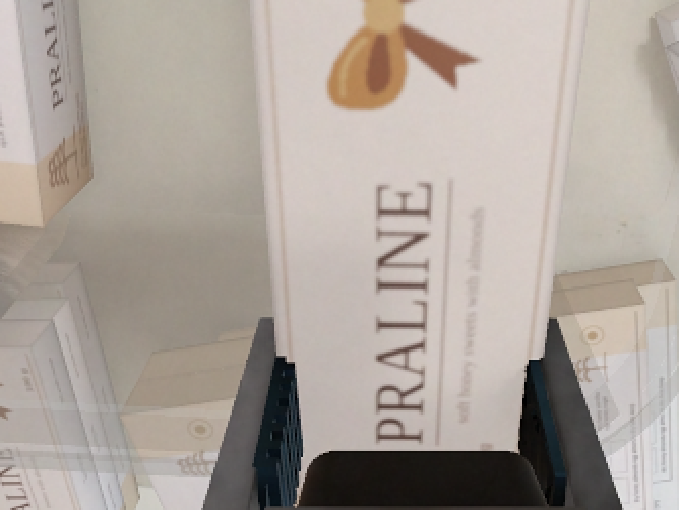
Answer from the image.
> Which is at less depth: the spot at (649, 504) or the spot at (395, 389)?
It's the spot at (395, 389).
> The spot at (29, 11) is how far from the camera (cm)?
26.8 centimeters.
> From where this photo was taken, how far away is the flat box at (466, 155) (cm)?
Its depth is about 12.4 centimeters.
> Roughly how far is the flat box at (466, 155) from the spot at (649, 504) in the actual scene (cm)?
It comes to 29.6 centimeters.
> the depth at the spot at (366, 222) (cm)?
I'd say 13.1 centimeters.
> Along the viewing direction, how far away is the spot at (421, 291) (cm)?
Somewhere near 13.6 centimeters.
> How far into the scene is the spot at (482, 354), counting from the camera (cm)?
14.2 centimeters or so.
